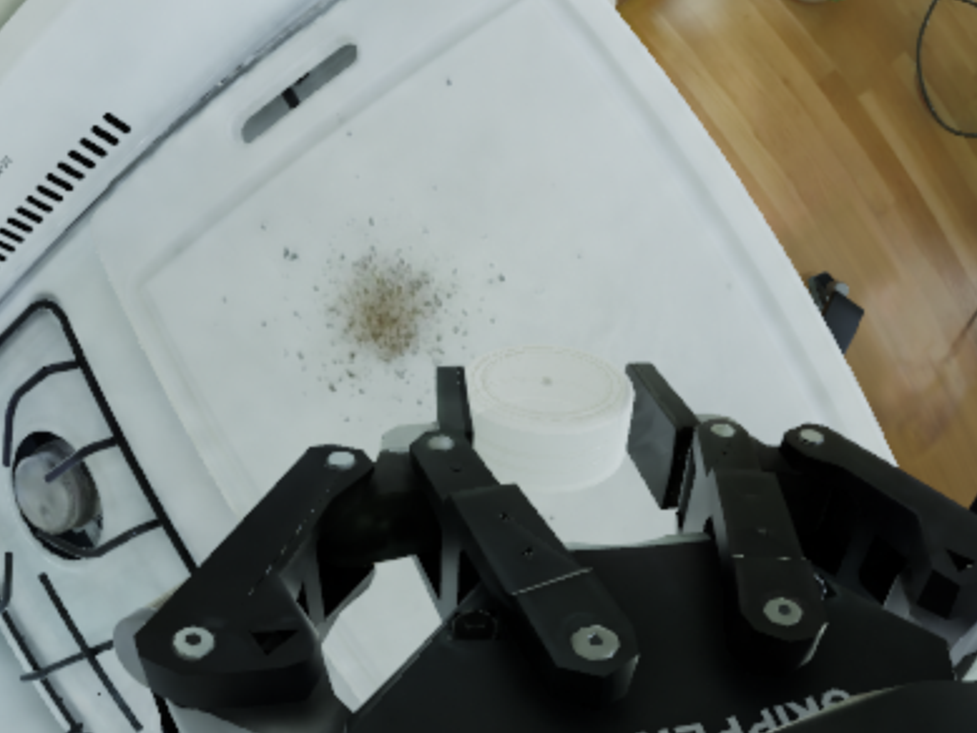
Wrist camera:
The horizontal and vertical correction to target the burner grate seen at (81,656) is 26.9 centimetres to the left and 28.2 centimetres down.
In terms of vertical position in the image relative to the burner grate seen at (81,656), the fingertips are further up.
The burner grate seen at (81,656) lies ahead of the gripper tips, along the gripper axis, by 13.1 centimetres.
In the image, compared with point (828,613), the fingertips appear higher.
